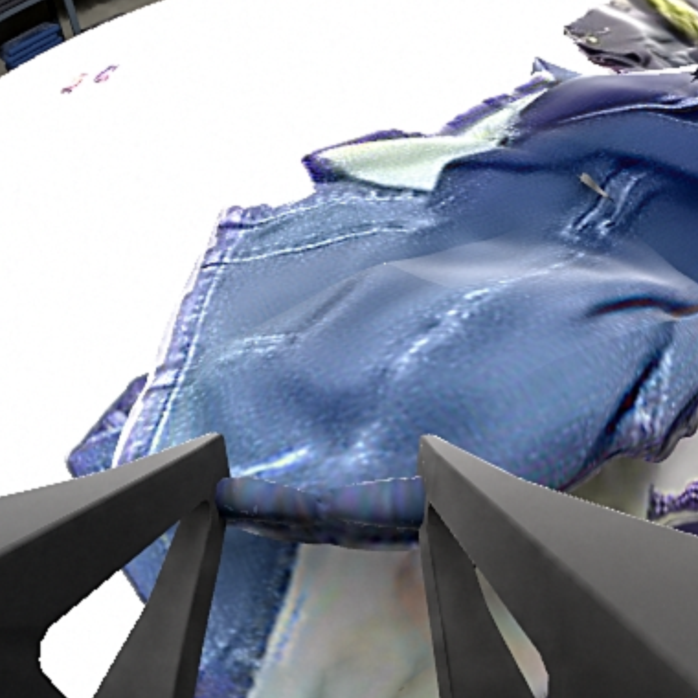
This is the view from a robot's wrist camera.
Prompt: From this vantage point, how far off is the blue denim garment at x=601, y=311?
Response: Depth: 12.6cm.

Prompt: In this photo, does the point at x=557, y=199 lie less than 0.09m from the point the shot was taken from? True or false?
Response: False

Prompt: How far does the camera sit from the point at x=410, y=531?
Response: Around 8.8cm.

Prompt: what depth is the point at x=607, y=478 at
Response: The depth is 18.0cm.

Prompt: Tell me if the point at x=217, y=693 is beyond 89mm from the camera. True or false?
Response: True

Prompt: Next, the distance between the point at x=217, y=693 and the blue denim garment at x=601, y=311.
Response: About 20.8cm.

